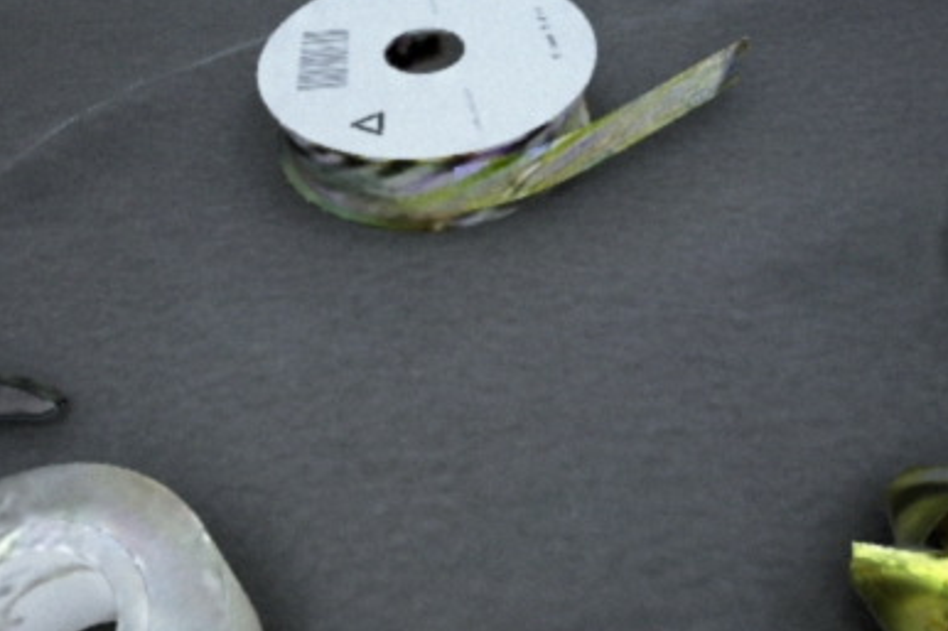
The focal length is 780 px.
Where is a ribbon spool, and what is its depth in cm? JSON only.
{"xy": [352, 79], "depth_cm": 18.5}
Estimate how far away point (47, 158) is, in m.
0.210
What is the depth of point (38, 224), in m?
0.198
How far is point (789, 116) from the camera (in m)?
0.193
